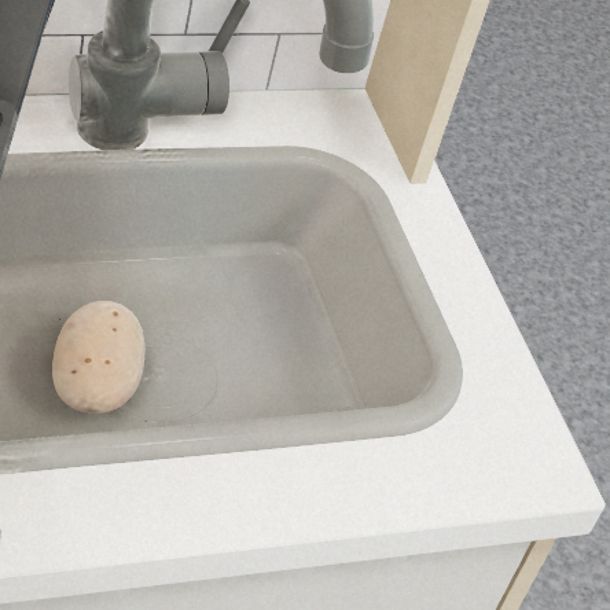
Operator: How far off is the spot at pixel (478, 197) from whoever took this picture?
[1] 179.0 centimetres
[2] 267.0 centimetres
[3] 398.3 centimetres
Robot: 1
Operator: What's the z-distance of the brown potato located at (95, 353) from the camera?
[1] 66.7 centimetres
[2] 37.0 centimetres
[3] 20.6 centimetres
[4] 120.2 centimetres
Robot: 1
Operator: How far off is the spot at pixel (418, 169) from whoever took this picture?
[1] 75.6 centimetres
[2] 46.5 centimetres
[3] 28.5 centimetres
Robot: 1
